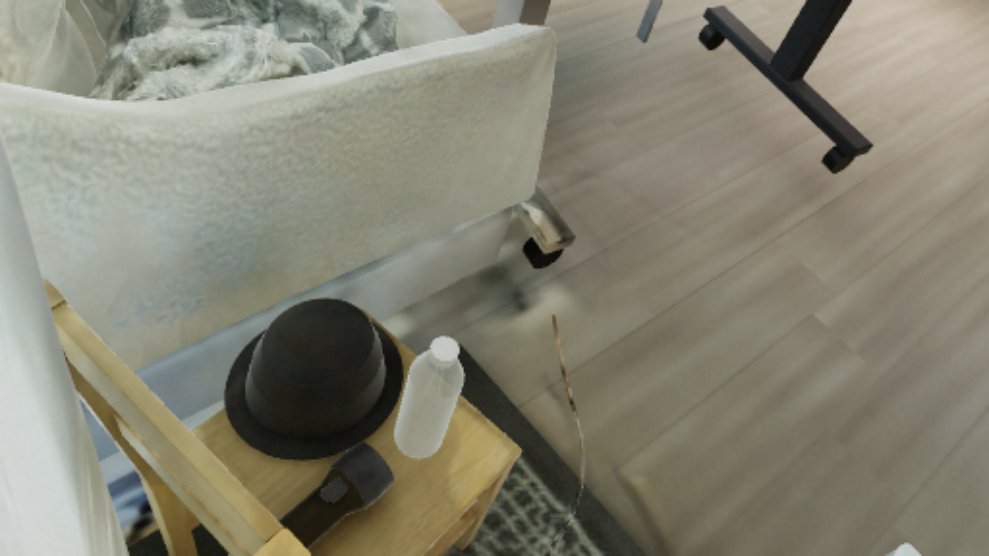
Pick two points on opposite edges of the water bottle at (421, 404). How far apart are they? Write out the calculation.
True size: about 5.7 cm
Opposite edges: (401, 399), (451, 413)
Size in pixels = sqrt((451 - 401)^2 + (413 - 399)^2) = 52 px
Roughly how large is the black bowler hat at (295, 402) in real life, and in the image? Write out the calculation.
True size: about 20.0 cm
Opposite edges: (251, 447), (374, 324)
Size in pixels = sqrt((374 - 251)^2 + (447 - 324)^2) = 174 px
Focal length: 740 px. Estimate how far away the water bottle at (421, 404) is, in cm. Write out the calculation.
Distance from the camera = focal length * true size / size in pixels = 740 * 5.7 / 52 = 81.1 cm
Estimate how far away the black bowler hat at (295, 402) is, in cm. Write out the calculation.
Distance from the camera = focal length * true size / size in pixels = 740 * 20.0 / 174 = 85.1 cm
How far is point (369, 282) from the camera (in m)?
1.211
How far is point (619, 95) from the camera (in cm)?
202.1
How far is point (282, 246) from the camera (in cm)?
97.9
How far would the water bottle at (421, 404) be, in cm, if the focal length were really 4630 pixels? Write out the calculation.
Distance from the camera = focal length * true size / size in pixels = 4630 * 5.7 / 52 = 507.5 cm
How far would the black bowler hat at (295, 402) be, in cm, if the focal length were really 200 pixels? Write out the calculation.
Distance from the camera = focal length * true size / size in pixels = 200 * 20.0 / 174 = 23.0 cm
